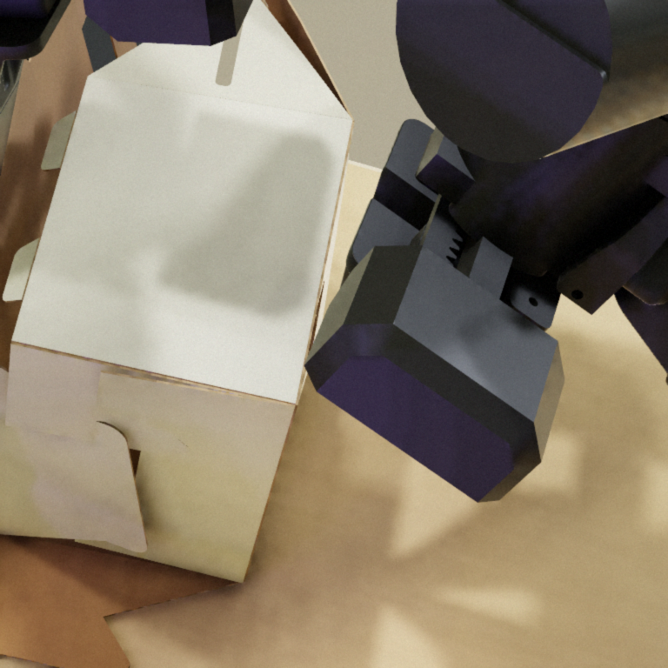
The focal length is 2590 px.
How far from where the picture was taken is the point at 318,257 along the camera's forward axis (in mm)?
749

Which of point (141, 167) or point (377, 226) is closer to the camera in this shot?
point (377, 226)

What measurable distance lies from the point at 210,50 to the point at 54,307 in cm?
10.8

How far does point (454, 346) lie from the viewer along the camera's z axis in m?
0.641

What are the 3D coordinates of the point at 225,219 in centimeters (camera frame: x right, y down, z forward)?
(-3.2, -3.3, 75.3)

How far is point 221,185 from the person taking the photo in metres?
0.760

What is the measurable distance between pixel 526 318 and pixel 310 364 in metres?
0.071

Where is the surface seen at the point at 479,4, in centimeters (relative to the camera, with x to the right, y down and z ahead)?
(3.2, -7.3, 57.5)

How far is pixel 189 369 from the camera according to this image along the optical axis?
72.4cm

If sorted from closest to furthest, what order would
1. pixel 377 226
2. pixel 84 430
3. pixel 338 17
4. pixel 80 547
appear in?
pixel 377 226
pixel 84 430
pixel 80 547
pixel 338 17

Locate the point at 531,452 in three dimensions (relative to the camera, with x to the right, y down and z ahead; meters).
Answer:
(0.049, 0.030, 0.645)

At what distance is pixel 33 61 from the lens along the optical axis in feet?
2.623

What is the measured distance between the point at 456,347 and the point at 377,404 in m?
0.024

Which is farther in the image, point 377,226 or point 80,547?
point 80,547

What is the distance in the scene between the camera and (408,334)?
634mm

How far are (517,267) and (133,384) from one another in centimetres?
11.5

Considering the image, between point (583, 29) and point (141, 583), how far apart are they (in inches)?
12.56

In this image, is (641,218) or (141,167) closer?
(641,218)

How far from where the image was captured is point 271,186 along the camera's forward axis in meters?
0.761

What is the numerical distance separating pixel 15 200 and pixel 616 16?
0.946ft

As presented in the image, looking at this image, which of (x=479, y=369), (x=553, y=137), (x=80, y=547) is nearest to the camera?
(x=553, y=137)

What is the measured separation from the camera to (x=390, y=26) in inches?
76.27

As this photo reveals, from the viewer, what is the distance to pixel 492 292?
67.3cm
